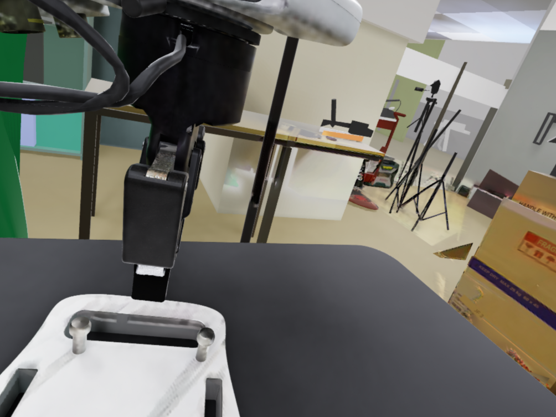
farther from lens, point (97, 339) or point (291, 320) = point (291, 320)
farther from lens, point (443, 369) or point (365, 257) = point (365, 257)
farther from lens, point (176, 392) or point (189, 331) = point (189, 331)
